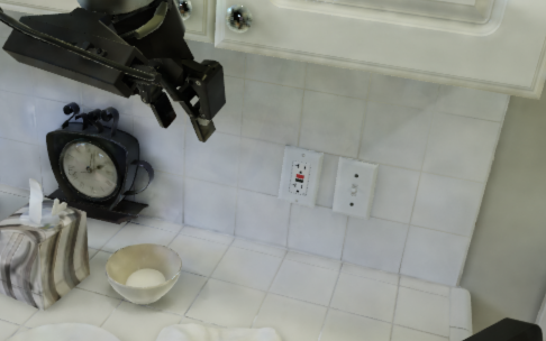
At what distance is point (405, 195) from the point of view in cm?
103.9

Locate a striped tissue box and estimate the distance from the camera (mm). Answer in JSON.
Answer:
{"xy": [27, 277], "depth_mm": 928}

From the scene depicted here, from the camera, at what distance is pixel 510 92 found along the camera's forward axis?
0.621 meters

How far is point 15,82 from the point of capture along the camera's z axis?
1.175 metres

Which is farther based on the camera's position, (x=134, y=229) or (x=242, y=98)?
(x=134, y=229)

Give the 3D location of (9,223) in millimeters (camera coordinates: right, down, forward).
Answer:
(-424, 86, 935)

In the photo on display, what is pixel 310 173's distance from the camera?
106.7cm

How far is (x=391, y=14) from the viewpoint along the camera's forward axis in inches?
24.42

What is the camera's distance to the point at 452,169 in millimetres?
995

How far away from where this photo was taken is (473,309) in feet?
3.617

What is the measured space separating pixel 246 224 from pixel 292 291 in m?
0.185

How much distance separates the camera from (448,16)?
607 mm

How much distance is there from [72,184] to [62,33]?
779mm

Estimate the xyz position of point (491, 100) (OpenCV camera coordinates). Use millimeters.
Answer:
(355, -114, 929)

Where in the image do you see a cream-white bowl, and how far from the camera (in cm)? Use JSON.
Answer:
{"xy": [123, 270], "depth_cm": 100.7}

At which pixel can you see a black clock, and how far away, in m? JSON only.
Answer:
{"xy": [96, 166], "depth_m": 1.143}

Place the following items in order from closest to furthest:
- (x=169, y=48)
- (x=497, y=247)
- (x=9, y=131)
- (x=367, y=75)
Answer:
1. (x=169, y=48)
2. (x=367, y=75)
3. (x=497, y=247)
4. (x=9, y=131)

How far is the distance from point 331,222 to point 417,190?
0.578 feet

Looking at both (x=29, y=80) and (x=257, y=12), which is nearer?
(x=257, y=12)

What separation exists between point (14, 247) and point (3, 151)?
16.30 inches

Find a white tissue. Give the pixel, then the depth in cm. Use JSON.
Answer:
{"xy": [36, 191], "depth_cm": 93.2}
